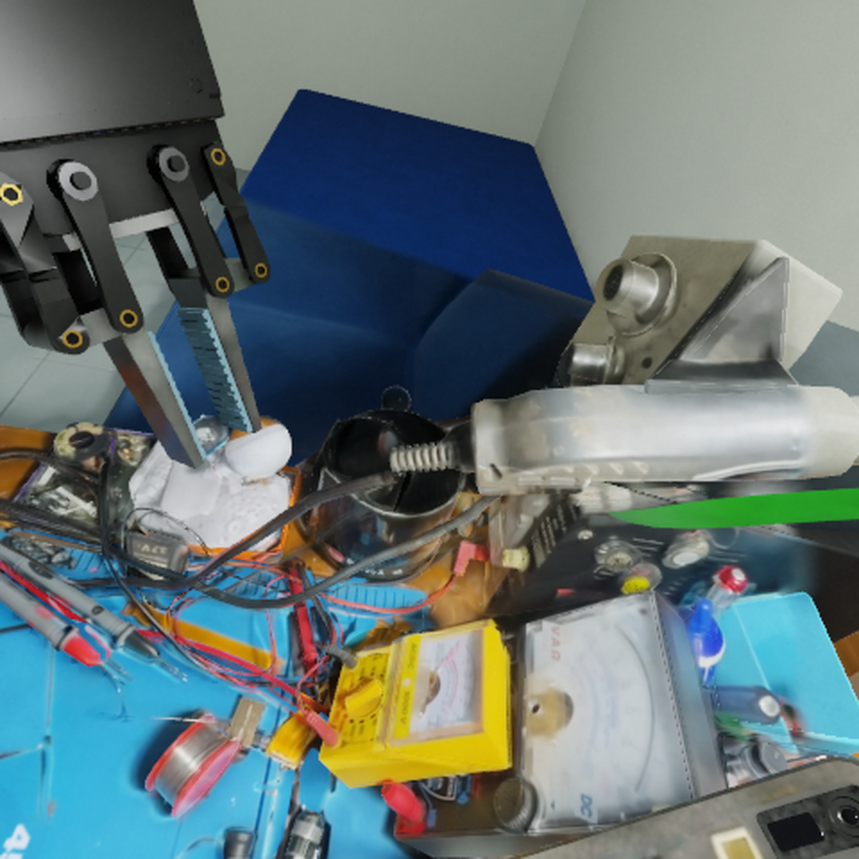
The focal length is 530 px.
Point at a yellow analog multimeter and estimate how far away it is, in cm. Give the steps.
Pixel: (405, 727)
Endpoints: (306, 718), (506, 699)
Span in the image = √((506 − 306)² + (718 − 699)²) = 201 px
Actual span ≈ 9.1 cm
Distance = focal length × actual span / span in the image = 530 × 9.1 / 201 = 24.0 cm
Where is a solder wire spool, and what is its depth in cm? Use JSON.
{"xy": [187, 761], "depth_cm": 24.5}
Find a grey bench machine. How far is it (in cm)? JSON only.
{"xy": [773, 396], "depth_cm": 16.6}
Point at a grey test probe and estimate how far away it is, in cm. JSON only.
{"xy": [119, 627], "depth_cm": 29.6}
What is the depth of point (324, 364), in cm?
88.2
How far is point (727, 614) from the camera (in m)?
0.267
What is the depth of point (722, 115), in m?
0.921
